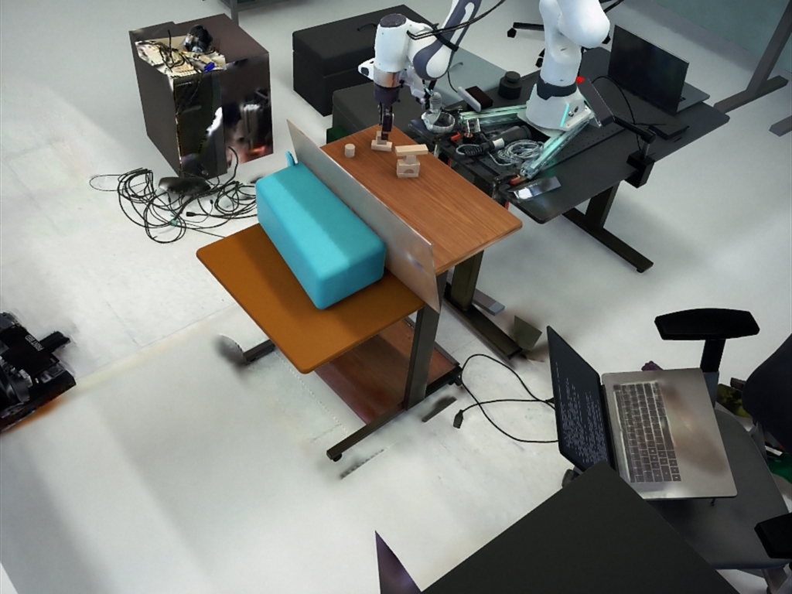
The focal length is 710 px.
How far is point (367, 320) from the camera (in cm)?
186.0
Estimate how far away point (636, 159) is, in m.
2.236
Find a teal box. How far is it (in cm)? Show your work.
Pixel: (299, 228)
Edge pixels: (279, 251), (346, 206)
Size in pixels = sqrt((346 - 279)^2 + (251 - 206)^2) = 81 px
Actual size: about 22.4 cm
Distance = focal length * actual size / size in pixels = 710 * 22.4 / 81 = 196.3 cm
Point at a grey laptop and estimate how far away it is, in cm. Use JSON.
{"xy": [685, 449], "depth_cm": 161.7}
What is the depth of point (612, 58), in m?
2.575
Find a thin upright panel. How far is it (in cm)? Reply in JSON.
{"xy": [420, 274], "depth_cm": 182.2}
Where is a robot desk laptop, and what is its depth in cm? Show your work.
Pixel: (646, 69)
Edge pixels: (611, 48), (704, 101)
Size in pixels = sqrt((704 - 611)^2 + (101 - 48)^2) = 107 px
Actual size: about 38.4 cm
Distance = focal length * actual size / size in pixels = 710 * 38.4 / 107 = 254.8 cm
